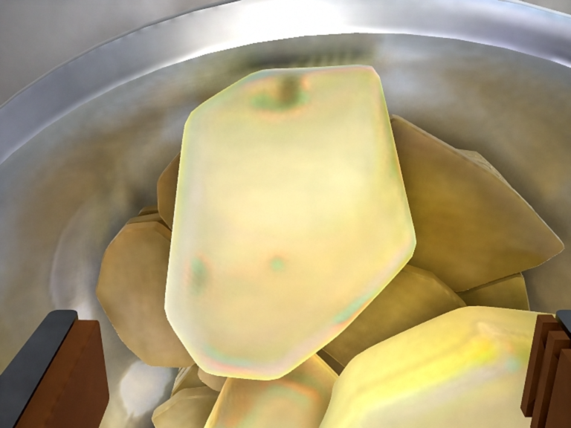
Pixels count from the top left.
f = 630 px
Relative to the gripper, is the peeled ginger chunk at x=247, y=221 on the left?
yes
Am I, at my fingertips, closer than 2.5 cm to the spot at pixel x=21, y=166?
no
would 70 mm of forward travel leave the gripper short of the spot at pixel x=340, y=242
no
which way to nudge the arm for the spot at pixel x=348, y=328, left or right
right
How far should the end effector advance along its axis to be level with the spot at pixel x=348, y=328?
5.3 cm
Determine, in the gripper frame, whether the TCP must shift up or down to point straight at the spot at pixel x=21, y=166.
up
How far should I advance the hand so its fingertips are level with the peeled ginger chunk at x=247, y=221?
3.4 cm
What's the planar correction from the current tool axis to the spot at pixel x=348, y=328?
1.1 cm to the right; 2.9 cm down
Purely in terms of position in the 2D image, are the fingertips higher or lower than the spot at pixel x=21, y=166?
lower
